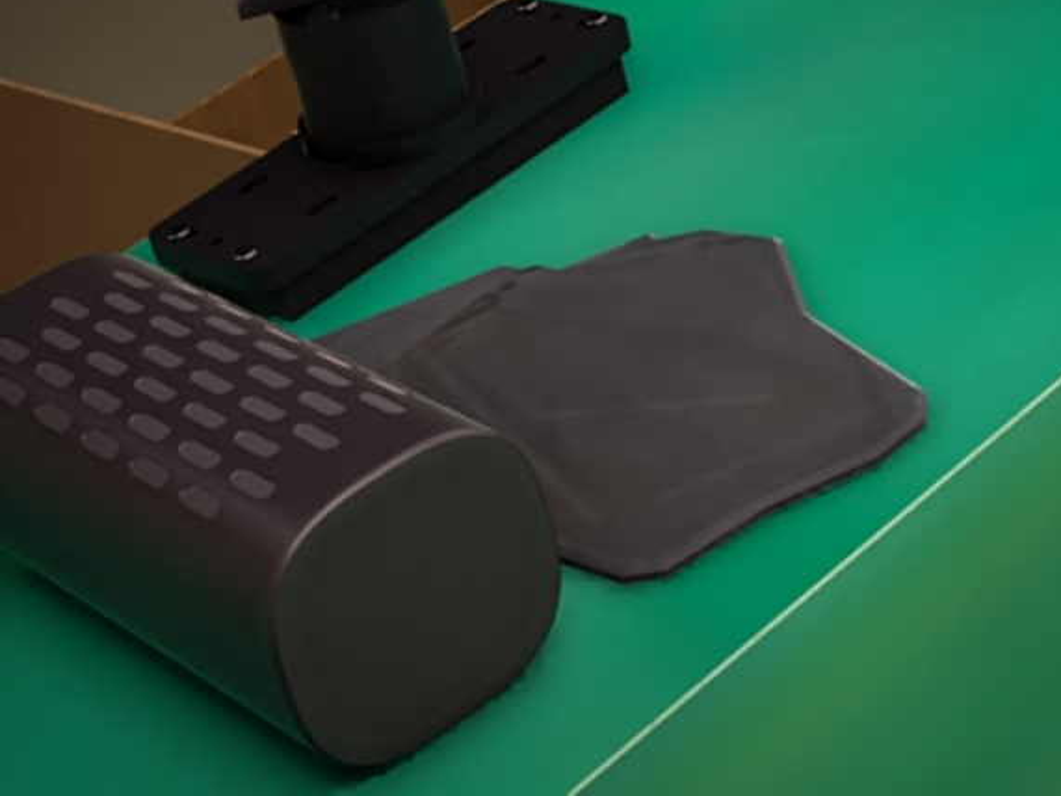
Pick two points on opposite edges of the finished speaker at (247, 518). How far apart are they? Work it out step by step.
Physical span ≈ 10.1 cm
Opposite edges: (178, 663), (329, 351)
Span in pixels = √((329 − 178)² + (663 − 351)²) = 347 px
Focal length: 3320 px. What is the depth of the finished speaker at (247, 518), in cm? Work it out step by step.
Distance = focal length × physical span ÷ span in pixels = 3320 × 10.1 ÷ 347 = 96.6 cm
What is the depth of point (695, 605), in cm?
98.4
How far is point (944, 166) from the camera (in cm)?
117.9
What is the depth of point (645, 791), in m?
0.92
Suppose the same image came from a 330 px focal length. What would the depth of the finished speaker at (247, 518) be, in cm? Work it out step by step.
Distance = focal length × physical span ÷ span in pixels = 330 × 10.1 ÷ 347 = 9.6 cm
